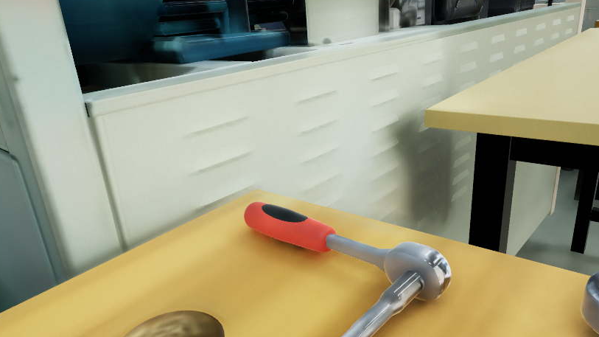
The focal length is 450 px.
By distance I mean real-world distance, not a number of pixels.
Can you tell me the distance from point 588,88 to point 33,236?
2.221 feet

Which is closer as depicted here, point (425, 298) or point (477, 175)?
point (425, 298)

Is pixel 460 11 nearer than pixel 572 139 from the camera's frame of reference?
No

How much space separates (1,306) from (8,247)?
0.218m

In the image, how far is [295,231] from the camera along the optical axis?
0.269 meters

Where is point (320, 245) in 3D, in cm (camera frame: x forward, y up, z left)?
(25.8, -4.4, -1.2)

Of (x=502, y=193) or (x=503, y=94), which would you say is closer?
(x=502, y=193)

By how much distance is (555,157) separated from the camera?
52.3 centimetres

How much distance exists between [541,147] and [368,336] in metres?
0.439

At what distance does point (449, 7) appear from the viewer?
93.9 centimetres

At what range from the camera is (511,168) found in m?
0.573

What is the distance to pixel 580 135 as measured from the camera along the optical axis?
469mm

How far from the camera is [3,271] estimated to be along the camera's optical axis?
1.678ft

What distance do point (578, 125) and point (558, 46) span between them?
0.720 m

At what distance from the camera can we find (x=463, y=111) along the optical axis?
1.787 feet

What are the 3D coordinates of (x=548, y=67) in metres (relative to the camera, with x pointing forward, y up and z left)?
(0.797, 0.176, -0.437)

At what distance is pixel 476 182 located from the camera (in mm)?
587
